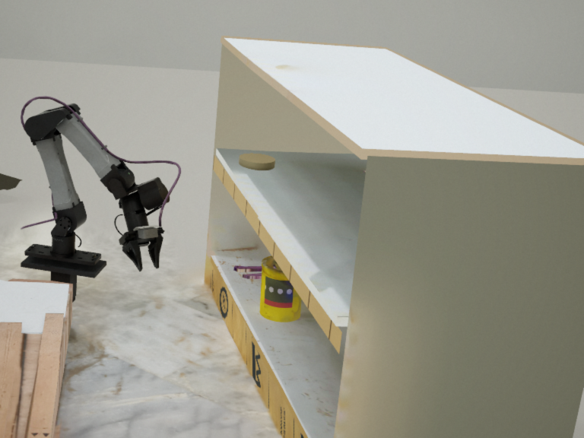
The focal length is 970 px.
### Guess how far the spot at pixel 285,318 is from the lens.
2.50 m

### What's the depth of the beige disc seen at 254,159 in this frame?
2.66 m

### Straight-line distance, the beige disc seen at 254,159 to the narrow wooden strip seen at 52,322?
0.71 m

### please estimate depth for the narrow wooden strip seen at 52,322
2.35 m

